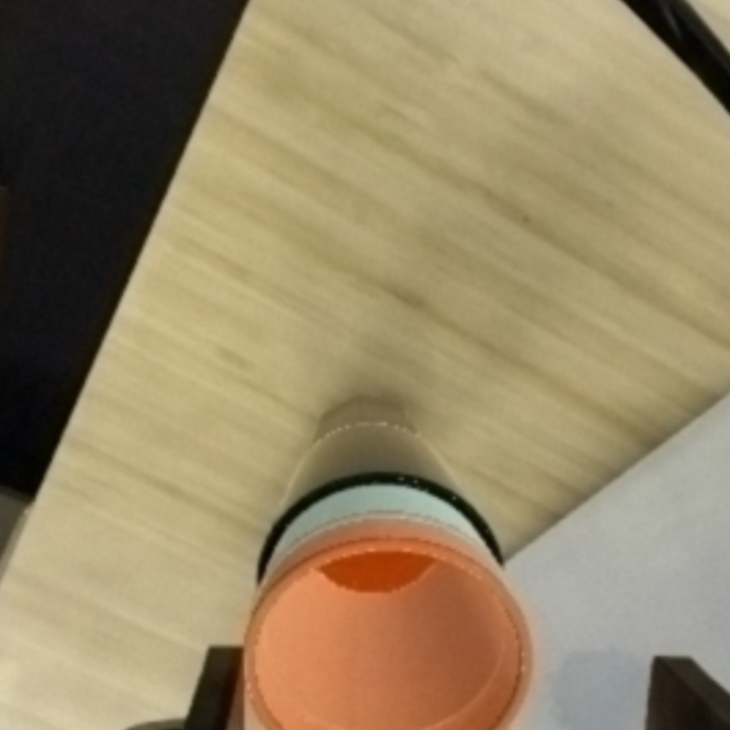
**Question:** Which is further off, the light cyan cup located at x=297, y=533 or the orange cup located at x=396, y=624?
**Answer:** The orange cup.

**Question:** How far away from the viewer does pixel x=407, y=28 sit?
**Answer:** 0.305 m.

**Question:** Kindly provide the distance between the orange cup located at x=396, y=624 and the light cyan cup located at x=297, y=533.
**Answer:** 0.076 m.

**Question:** How far is pixel x=344, y=267 to pixel x=509, y=396?
**Answer:** 0.097 m.

**Question:** what depth is pixel x=509, y=396 at
**Answer:** 0.341 m.

